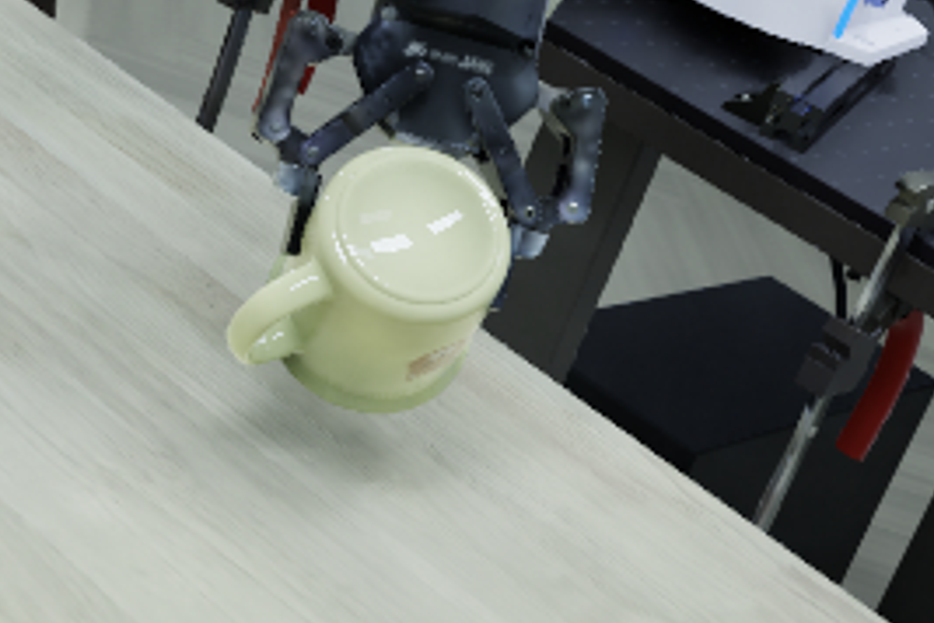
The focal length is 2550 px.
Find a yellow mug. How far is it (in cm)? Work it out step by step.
Position in the image: (397, 229)
Opposite edges: (312, 391), (468, 171)
Size in the image = √((468 - 312)² + (391 - 171)²) = 270 px
Actual size ≈ 12.0 cm
Distance from the camera = focal length × actual size / size in the image = 2550 × 12.0 / 270 = 113.3 cm
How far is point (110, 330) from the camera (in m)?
1.160
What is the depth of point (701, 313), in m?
2.496
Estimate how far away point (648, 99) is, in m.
1.538
